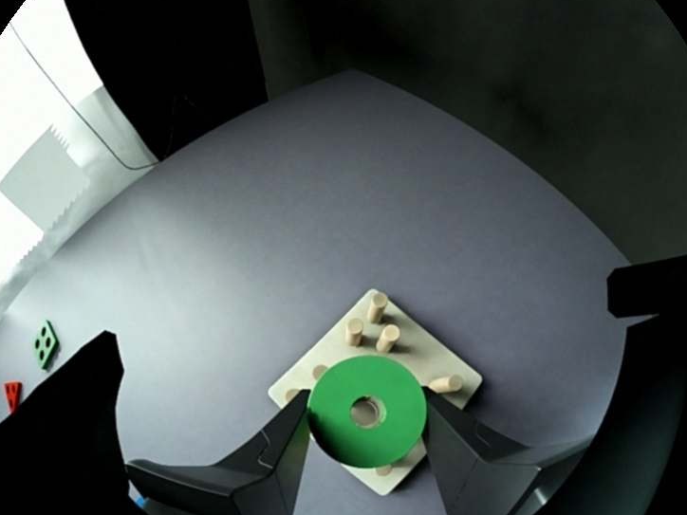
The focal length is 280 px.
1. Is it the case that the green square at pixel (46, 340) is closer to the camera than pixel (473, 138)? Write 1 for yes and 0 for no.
1
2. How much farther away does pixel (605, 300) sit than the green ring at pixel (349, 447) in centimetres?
11.9cm
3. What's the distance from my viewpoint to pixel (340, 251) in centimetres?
23.3cm
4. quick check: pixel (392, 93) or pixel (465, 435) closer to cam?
Pixel (465, 435)
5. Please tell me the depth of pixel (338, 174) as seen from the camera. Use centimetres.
27.7cm
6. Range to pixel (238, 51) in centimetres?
101.7cm
